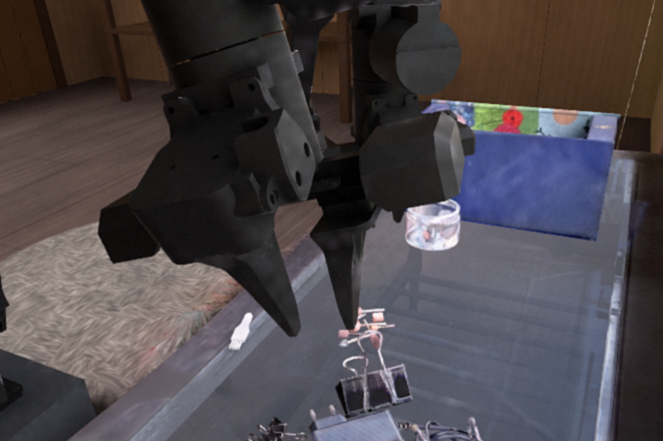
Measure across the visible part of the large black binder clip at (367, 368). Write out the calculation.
True size ≈ 6.7 cm
Edge pixels: (359, 336), (378, 409)
Size in pixels = √((378 − 359)² + (409 − 336)²) = 75 px
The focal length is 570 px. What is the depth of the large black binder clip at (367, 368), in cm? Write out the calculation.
Depth = focal length × true size / size in pixels = 570 × 6.7 / 75 = 50.9 cm
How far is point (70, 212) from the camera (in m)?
1.954
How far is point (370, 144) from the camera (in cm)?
25.1
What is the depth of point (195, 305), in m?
0.820
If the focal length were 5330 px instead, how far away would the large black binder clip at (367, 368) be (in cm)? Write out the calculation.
Depth = focal length × true size / size in pixels = 5330 × 6.7 / 75 = 476.1 cm
